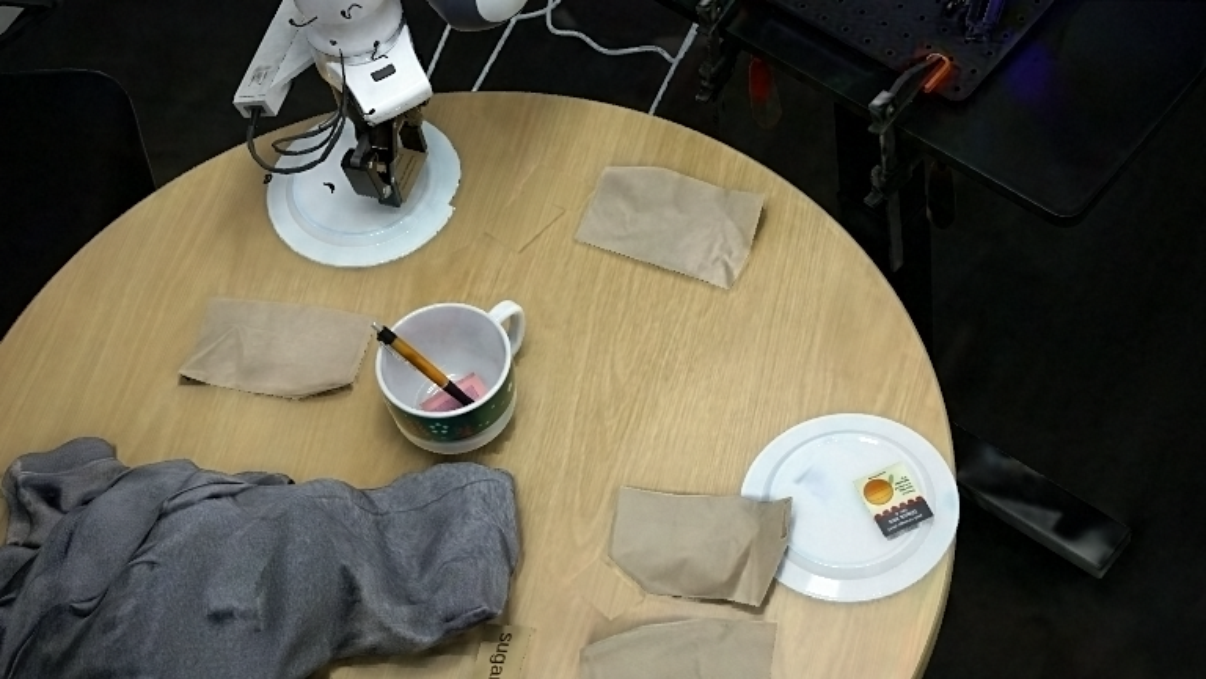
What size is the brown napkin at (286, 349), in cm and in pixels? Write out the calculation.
Actual span ~ 15.8 cm
Edge pixels: (198, 336), (360, 360)
Span in pixels = sqrt((360 - 198)**2 + (360 - 336)**2) = 164 px
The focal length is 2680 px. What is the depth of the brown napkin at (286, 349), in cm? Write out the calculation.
Depth = focal length * actual span / span in pixels = 2680 * 15.8 / 164 = 258.2 cm
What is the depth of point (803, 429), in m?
2.354
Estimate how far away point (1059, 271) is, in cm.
330.0
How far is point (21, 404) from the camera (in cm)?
246.3
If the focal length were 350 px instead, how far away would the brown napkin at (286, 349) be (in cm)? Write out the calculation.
Depth = focal length * actual span / span in pixels = 350 * 15.8 / 164 = 33.7 cm
